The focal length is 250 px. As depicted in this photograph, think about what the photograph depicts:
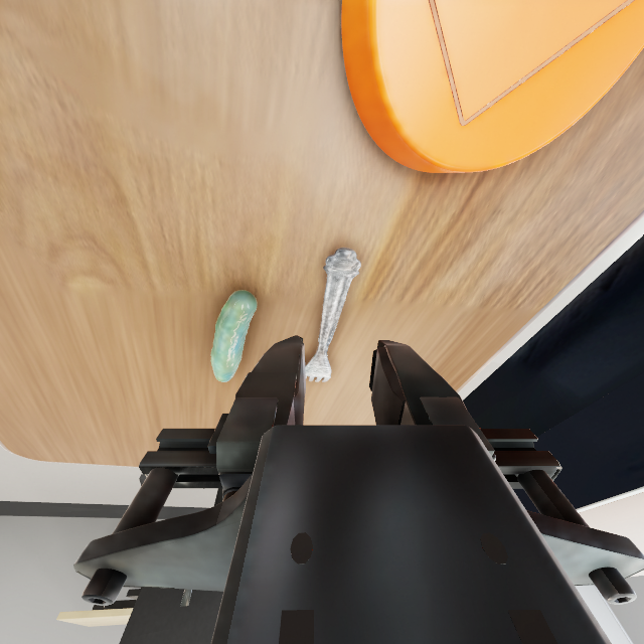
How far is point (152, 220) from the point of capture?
11.9 cm

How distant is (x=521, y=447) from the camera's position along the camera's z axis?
2.56 inches

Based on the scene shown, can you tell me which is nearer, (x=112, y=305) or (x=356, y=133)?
(x=356, y=133)

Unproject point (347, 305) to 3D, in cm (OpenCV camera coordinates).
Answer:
(1.6, -1.1, 15.6)

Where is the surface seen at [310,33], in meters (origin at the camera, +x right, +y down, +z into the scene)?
(-0.004, -0.099, 0.085)

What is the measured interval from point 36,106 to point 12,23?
21 mm

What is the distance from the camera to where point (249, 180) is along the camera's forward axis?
0.111 m

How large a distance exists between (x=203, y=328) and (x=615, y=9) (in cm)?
20.2

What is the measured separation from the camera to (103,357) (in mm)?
172

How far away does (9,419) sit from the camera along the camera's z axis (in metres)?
0.209

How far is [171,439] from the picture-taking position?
6.4cm

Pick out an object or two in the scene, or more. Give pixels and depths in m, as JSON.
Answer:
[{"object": "grey fork", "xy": [337, 274], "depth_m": 0.138}, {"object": "green cucumber", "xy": [224, 339], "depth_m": 0.145}]

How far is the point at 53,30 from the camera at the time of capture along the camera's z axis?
0.268 feet

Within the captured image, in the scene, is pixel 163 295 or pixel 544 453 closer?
pixel 544 453

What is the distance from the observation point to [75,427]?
0.222 meters

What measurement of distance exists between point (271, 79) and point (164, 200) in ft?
0.222

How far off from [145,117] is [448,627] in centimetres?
14.9
